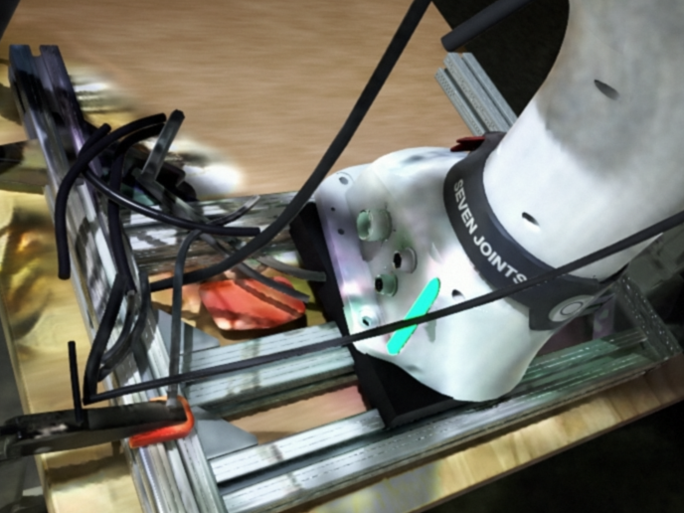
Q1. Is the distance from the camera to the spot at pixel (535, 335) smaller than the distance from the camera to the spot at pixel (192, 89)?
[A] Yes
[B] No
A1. A

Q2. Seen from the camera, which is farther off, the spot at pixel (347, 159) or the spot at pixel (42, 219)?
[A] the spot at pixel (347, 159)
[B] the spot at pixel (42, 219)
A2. A

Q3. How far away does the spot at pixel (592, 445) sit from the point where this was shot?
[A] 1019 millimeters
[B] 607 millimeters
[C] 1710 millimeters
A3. C

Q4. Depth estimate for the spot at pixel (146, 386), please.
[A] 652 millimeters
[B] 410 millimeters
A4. B

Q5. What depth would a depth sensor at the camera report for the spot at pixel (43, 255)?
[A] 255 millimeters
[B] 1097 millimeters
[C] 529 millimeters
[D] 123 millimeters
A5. C

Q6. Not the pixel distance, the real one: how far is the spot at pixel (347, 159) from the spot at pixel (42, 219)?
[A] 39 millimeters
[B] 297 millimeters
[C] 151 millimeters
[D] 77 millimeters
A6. B

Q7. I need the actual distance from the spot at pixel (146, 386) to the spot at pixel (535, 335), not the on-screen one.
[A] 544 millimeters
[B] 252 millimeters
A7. B

